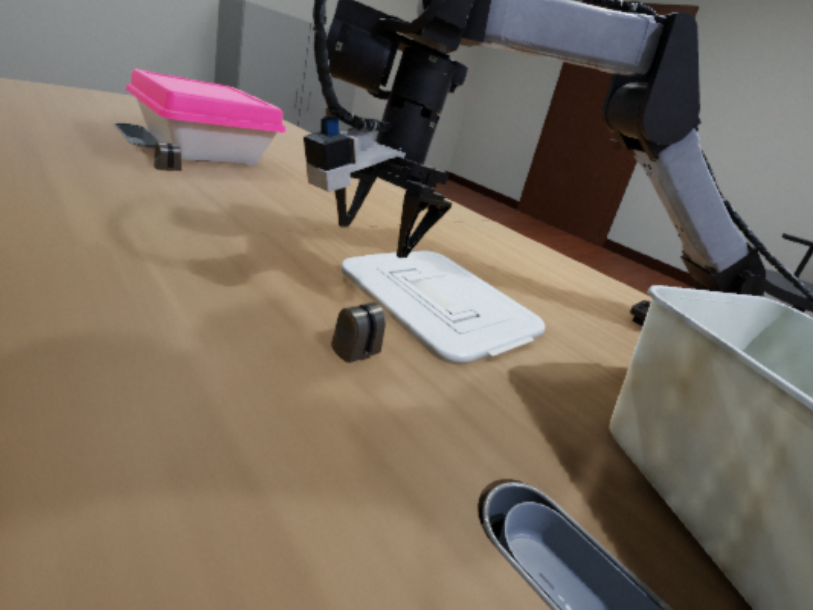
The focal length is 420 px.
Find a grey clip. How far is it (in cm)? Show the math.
Position in the image: (356, 330)
Edges: (358, 305), (358, 359)
Apparent size = 359 − 305 = 54 px
Actual size ≈ 5.2 cm
Distance from the camera = focal length × actual size / apparent size = 420 × 5.2 / 54 = 40.4 cm
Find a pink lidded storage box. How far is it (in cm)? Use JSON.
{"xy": [223, 139], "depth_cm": 88.6}
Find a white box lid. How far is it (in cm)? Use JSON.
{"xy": [450, 333], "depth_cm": 47.5}
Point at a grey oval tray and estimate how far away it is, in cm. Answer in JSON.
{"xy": [586, 565], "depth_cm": 28.6}
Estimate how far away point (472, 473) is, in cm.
31.4
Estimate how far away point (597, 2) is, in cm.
43.1
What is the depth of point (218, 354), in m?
0.369
